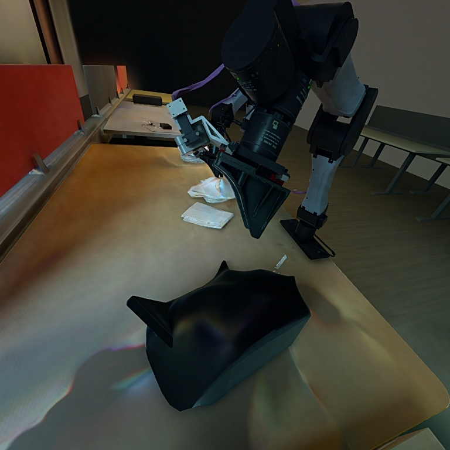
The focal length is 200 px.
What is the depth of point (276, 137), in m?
0.256
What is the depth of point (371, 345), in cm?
45.9
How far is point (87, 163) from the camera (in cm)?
103.9
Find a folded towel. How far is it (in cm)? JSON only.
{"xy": [198, 214], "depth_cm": 77.3}
